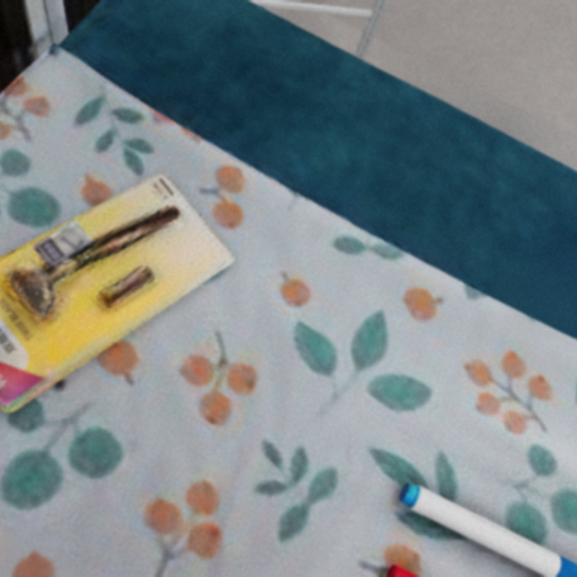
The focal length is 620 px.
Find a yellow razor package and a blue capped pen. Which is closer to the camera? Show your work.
Yellow razor package: pixel (157, 263), depth ≈ 44.2 cm
Blue capped pen: pixel (505, 537), depth ≈ 39.7 cm
Compare the depths: 39.7 < 44.2
Closer: blue capped pen
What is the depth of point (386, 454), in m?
0.42
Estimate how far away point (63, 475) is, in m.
0.38
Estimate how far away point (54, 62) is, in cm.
50.7
